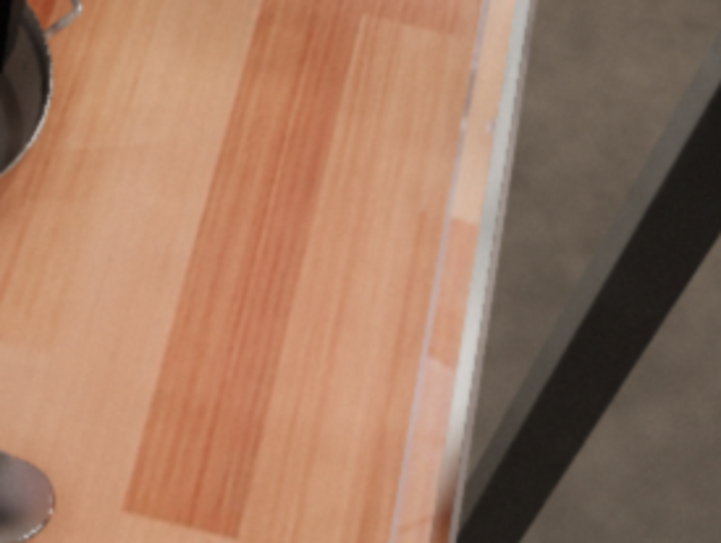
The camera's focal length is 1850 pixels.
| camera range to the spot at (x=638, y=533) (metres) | 1.56 |
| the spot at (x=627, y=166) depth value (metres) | 1.77 |
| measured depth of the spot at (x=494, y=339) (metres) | 1.63 |
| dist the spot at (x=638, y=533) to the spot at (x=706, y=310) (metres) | 0.24 |
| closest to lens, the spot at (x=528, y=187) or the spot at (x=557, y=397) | spot at (x=557, y=397) |
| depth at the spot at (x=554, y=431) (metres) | 1.12 |
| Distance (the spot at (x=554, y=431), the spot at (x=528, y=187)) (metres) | 0.64 |
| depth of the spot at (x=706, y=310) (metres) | 1.69 |
